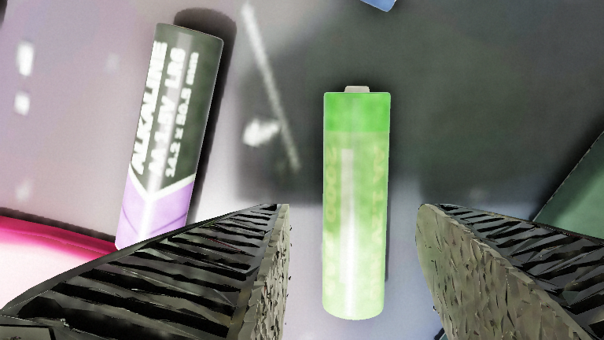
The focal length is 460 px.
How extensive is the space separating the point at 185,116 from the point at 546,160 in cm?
8.3

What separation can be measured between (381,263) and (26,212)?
0.279ft

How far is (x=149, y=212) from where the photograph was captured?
9.7cm

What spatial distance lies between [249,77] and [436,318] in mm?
75

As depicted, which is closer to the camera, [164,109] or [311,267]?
[164,109]

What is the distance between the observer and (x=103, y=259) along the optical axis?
6.0 cm

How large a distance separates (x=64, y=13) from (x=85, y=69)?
13mm

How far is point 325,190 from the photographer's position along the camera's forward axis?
0.10 m

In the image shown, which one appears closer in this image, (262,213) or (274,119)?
(262,213)

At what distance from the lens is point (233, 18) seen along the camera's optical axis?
104 millimetres

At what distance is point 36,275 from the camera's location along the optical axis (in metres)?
0.11

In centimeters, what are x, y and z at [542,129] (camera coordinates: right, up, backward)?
(5.6, 0.9, -10.8)

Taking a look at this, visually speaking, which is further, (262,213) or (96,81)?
(96,81)

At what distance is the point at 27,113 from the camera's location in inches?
4.25

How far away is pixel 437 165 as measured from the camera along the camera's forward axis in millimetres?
110

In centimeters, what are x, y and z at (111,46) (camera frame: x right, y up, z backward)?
(-4.3, 2.8, -10.5)

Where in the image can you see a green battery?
(364,169)

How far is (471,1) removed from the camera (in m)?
0.10
